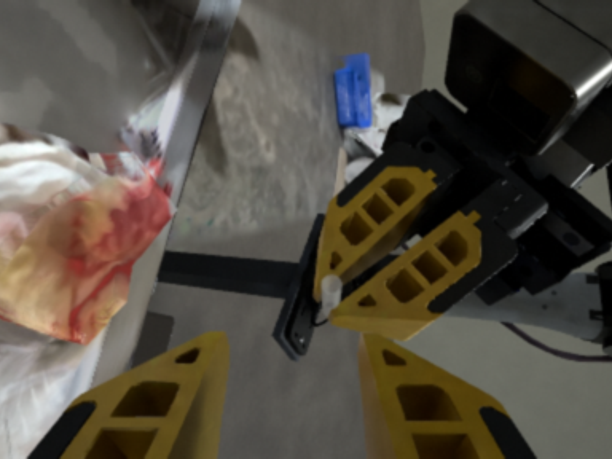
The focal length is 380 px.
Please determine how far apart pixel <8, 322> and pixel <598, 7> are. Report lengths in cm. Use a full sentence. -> distance from pixel <8, 322> to pixel <598, 7> is roughly 26.9 cm
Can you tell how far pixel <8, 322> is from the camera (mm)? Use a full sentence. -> Pixel <8, 322> has a depth from the camera of 200 mm.
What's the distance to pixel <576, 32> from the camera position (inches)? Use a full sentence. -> In camera coordinates, pixel <576, 32> has a depth of 3.6 in.
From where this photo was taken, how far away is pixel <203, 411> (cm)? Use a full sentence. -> In this image, the depth of pixel <203, 411> is roughly 8.9 cm.
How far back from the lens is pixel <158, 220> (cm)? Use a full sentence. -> The depth of pixel <158, 220> is 23.4 cm.
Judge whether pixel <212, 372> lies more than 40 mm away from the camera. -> yes
